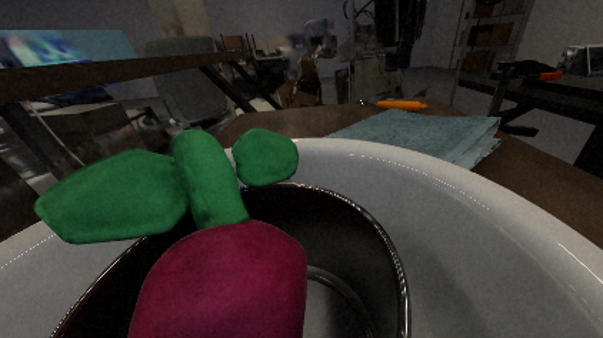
What's the range from the camera to point x=229, y=190? Round it. Tell me briefly.
Point x=229, y=190 sits 9 centimetres from the camera.

Distance between the orange handled fork near x=406, y=106 and point x=309, y=89 please
Round it. Answer in a sentence.
Point x=309, y=89 lies at a distance from the orange handled fork near x=406, y=106 of about 180 centimetres.

I'd like to know the distance between the pink plush radish near x=252, y=275 and point x=323, y=193. Round it. Answer in a sentence.
The estimated distance from point x=323, y=193 to the pink plush radish near x=252, y=275 is 4 centimetres.

Which of the orange handled fork near x=406, y=106 and the pink plush radish near x=252, y=275 is the camera farther from? Answer in a sentence.
Of the orange handled fork near x=406, y=106 and the pink plush radish near x=252, y=275, the more remote from the camera is the orange handled fork.

How far back from the lens is point x=267, y=119? Round it. Tell me briefly.
Point x=267, y=119 sits 47 centimetres from the camera.

Can you tell how far point x=505, y=206 is from the camera? Round it. Tell me briefly.
The camera is separated from point x=505, y=206 by 7 centimetres.

What depth does the camera see point x=323, y=193 at? Round it. Tell me briefly.
Measured from the camera, point x=323, y=193 is 10 centimetres away.

